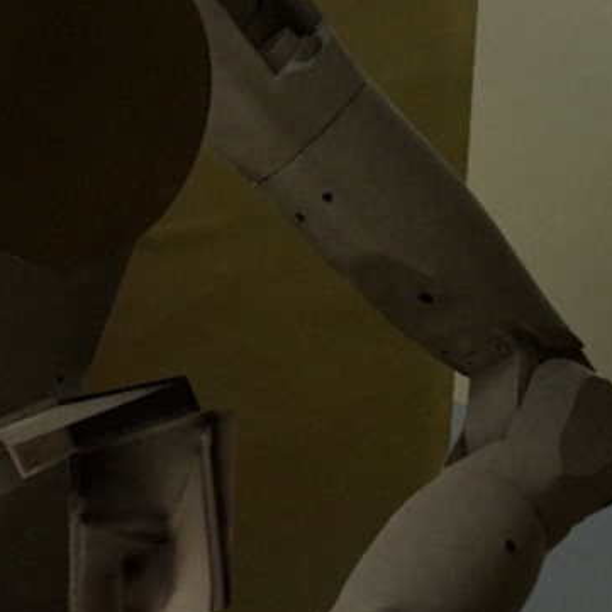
Camera-to-point at (472, 282) range in meters? No need to be exact. Digits only.
1.5
Can you tell how far the grey-brown box near (156, 584) is from the camera in meters? No need to be exact. Digits only.
1.0
Which of the point at (228, 470) or the point at (546, 543) is the shorter distance from the camera?
point at (228, 470)
